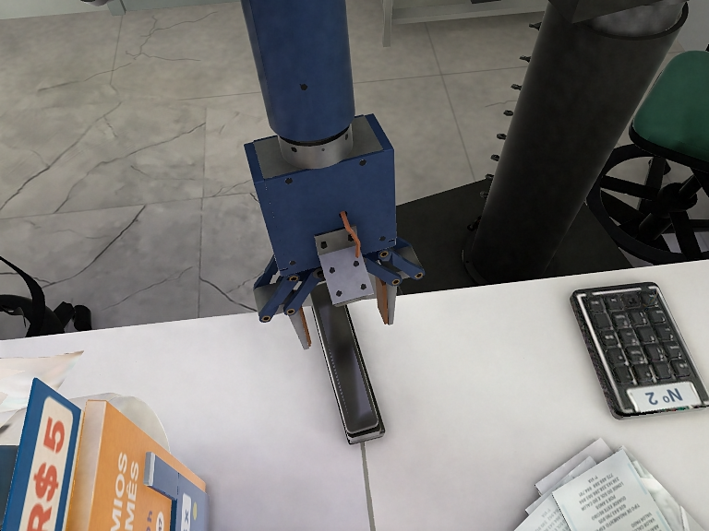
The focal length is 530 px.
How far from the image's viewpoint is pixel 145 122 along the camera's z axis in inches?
76.02

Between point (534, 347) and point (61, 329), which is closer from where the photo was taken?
point (534, 347)

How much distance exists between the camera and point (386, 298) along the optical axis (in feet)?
1.375

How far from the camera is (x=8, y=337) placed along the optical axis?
4.886 feet

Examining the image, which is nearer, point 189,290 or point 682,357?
point 682,357

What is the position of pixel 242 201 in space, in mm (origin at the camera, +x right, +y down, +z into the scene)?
(-365, -209, 1731)

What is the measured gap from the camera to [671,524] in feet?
1.498

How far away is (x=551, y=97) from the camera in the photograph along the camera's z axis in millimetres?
705

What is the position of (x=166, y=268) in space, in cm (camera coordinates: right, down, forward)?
(-56.6, 1.0, 160.0)

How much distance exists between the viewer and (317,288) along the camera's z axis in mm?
530

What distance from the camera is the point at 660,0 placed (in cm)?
54.2

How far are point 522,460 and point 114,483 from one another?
0.361 metres

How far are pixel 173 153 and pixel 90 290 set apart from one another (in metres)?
0.563

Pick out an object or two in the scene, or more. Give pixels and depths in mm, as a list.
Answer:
- black stapler (359, 413): 479 mm
- black number keypad (618, 320): 550 mm

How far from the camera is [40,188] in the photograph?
5.821 ft

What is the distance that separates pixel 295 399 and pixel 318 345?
0.062 m

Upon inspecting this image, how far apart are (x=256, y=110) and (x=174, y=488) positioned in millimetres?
1753

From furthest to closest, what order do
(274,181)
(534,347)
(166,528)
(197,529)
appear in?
1. (534,347)
2. (197,529)
3. (166,528)
4. (274,181)
